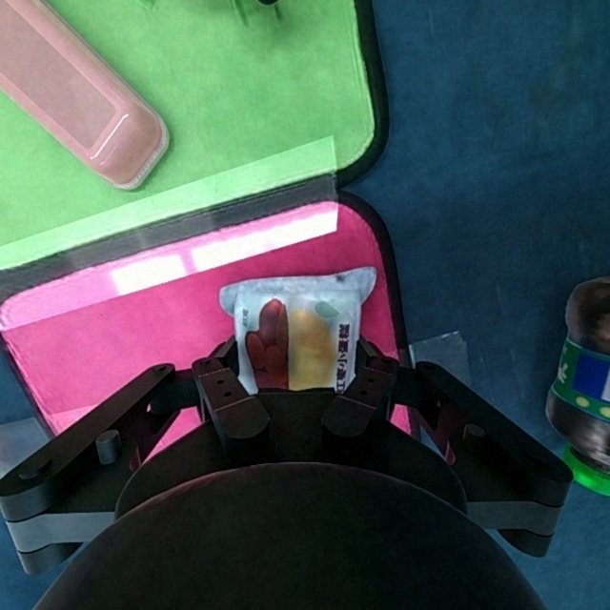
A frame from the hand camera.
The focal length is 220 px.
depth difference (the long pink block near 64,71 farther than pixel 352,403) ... 1.5 inches
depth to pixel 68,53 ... 4.0 inches
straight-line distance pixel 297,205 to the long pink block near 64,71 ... 5.0 inches
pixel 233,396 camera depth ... 2.8 inches
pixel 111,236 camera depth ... 5.7 inches
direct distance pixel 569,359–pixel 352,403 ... 7.8 inches
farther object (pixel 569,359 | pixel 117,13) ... pixel 569,359
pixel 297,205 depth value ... 5.6 inches
